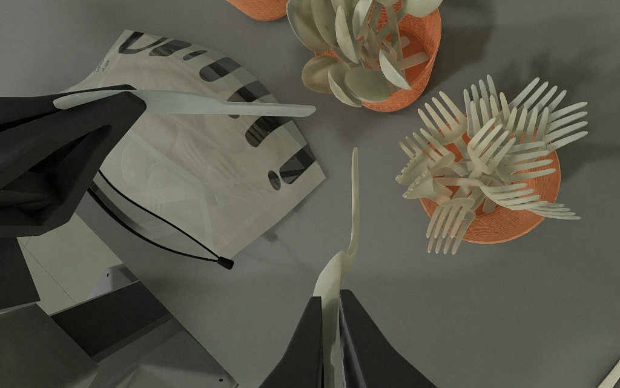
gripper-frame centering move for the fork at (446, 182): 112 millimetres right, then 69 millimetres down.
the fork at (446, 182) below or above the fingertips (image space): Above.
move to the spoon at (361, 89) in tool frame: 33 millimetres right, then 13 millimetres up, then 207 millimetres forward.
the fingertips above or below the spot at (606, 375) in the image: Above.
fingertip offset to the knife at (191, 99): 59 millimetres left, then 35 millimetres up, then 95 millimetres forward.
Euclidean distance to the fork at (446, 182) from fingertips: 258 millimetres.
